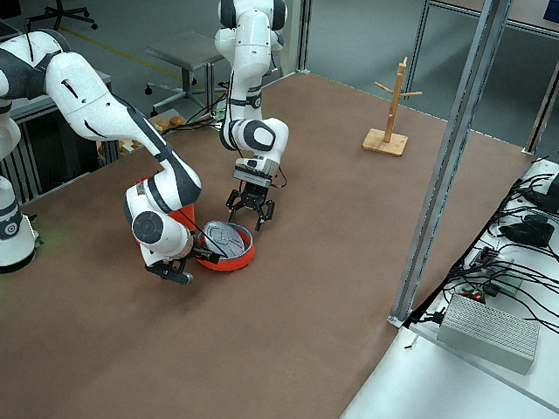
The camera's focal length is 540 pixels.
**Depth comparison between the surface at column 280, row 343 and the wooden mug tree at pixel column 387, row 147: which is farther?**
the wooden mug tree at pixel column 387, row 147

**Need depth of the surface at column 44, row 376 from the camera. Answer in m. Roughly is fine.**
about 1.3m

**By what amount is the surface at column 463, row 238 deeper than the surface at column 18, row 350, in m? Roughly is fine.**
about 0.4m

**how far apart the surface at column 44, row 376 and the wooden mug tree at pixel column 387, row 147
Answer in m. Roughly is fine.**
about 1.5m

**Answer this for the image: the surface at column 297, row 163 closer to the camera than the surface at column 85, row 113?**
nope

